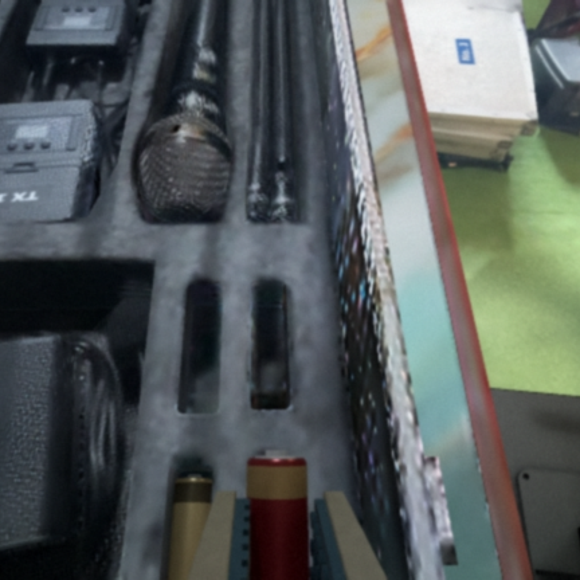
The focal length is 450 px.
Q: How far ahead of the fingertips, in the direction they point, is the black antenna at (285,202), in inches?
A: 5in.
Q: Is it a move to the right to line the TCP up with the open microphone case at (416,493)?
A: Yep.
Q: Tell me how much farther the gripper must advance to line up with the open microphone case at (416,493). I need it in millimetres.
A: 12mm.
